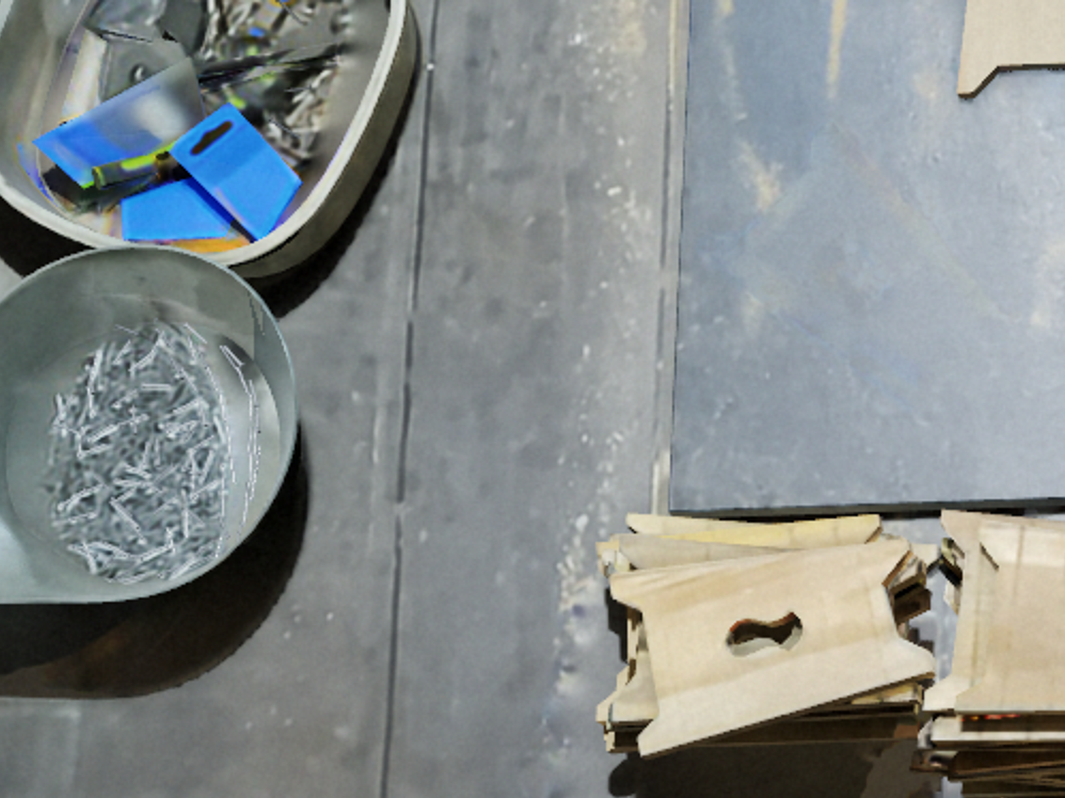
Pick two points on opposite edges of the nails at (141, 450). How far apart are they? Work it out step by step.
Real size ≈ 15.8 cm
Edge pixels: (6, 450), (279, 450)
Size in pixels = 279 − 6 = 273 px
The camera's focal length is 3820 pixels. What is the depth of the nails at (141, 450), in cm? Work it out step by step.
Distance = focal length × real size / size in pixels = 3820 × 15.8 / 273 = 221.1 cm
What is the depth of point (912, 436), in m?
2.112
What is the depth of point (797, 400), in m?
2.133
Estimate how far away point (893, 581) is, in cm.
196.2
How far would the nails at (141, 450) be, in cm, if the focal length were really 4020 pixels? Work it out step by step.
Distance = focal length × real size / size in pixels = 4020 × 15.8 / 273 = 232.7 cm
